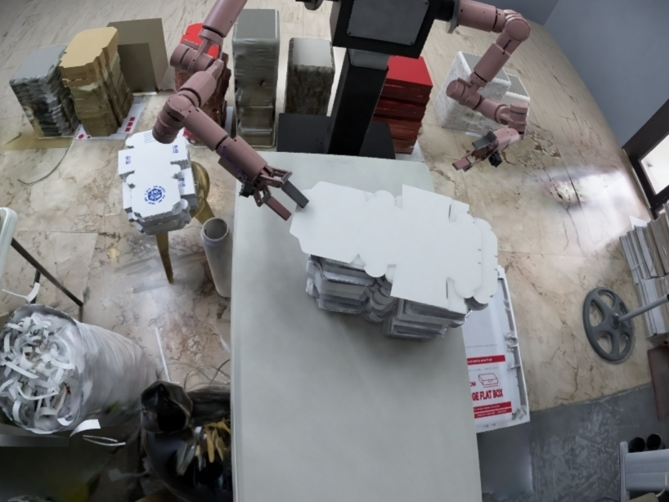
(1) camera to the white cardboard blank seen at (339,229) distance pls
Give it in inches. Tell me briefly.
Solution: I'd estimate 29.3 inches.
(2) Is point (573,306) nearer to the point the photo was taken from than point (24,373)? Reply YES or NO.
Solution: NO.
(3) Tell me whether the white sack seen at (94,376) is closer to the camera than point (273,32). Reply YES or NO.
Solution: YES.
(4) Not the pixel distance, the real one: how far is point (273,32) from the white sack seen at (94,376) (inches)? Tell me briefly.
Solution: Best guess: 59.6 inches.
